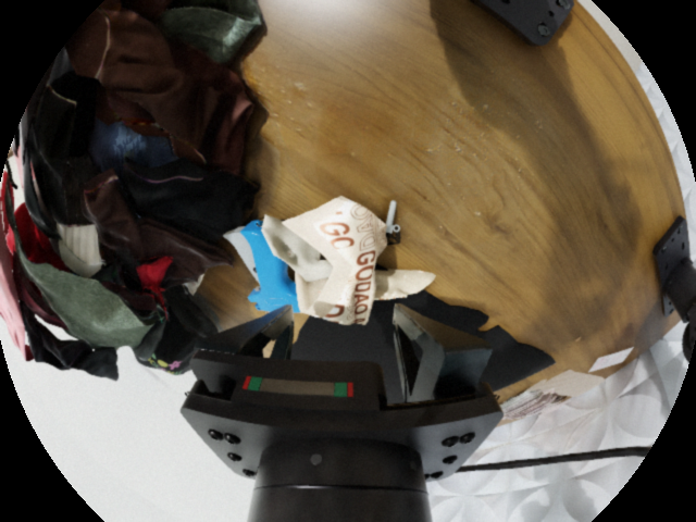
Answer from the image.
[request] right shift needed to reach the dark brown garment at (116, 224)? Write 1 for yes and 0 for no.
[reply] 0
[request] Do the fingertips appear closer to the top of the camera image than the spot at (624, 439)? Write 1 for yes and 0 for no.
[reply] 1
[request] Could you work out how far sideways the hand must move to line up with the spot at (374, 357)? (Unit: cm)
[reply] right 4.1
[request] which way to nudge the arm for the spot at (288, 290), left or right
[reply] left
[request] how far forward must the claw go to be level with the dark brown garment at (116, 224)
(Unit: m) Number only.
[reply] 0.027
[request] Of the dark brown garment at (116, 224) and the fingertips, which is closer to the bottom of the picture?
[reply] the fingertips
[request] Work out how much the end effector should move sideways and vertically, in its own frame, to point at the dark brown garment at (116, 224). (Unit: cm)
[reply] left 21.6 and up 6.5
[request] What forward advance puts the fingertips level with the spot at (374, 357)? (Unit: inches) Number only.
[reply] 5.1
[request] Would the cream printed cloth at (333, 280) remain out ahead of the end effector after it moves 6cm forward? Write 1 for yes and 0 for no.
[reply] 0
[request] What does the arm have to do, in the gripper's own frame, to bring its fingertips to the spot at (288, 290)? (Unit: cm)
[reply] left 6.5, down 4.2 and forward 10.7
